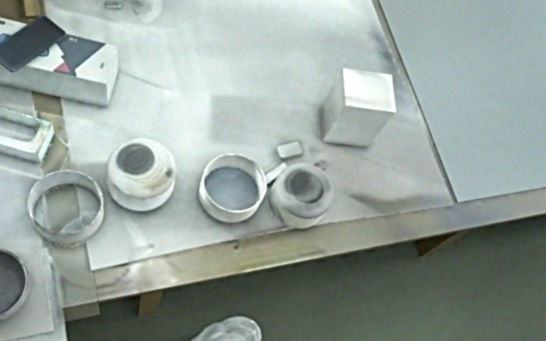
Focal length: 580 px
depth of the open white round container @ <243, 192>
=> Somewhere near 1.39 m.
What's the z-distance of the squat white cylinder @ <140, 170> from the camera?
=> About 1.24 m.
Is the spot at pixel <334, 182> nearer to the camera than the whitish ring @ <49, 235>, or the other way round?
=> Should be the whitish ring @ <49, 235>.
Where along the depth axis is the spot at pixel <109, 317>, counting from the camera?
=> I'd say 1.55 m.
